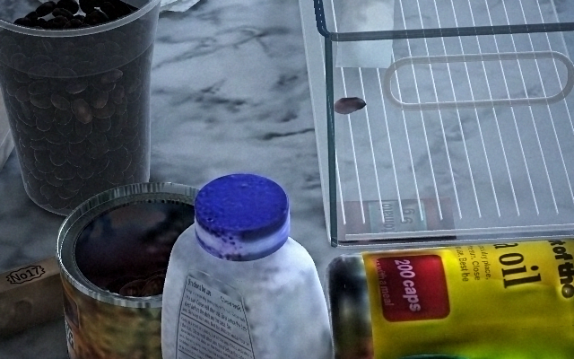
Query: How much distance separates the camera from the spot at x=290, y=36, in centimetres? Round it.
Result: About 126 cm
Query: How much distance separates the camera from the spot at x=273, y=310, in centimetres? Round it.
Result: About 92 cm
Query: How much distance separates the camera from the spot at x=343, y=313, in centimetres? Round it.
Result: About 96 cm
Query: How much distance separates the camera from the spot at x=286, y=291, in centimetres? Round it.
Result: About 93 cm
